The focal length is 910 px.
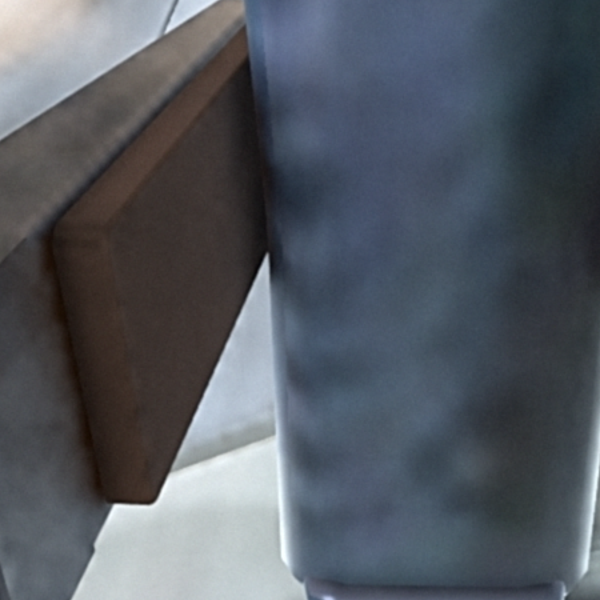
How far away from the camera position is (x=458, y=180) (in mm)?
71

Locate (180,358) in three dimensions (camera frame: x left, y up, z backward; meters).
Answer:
(0.008, -0.004, -0.065)

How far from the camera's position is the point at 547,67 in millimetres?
65

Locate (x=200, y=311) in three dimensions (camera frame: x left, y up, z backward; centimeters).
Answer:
(0.7, -0.1, -6.9)

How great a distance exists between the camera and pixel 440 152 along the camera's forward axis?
0.070 metres

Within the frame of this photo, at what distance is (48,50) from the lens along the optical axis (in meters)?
0.619

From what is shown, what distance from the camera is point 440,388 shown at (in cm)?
8.1

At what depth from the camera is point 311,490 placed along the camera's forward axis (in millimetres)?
90

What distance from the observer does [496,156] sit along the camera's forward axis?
2.73 inches

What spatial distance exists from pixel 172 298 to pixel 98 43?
517 mm

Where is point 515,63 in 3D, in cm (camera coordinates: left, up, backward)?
(-1.6, 1.8, -6.5)

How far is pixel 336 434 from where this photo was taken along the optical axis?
85 millimetres

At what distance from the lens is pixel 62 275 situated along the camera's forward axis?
53mm
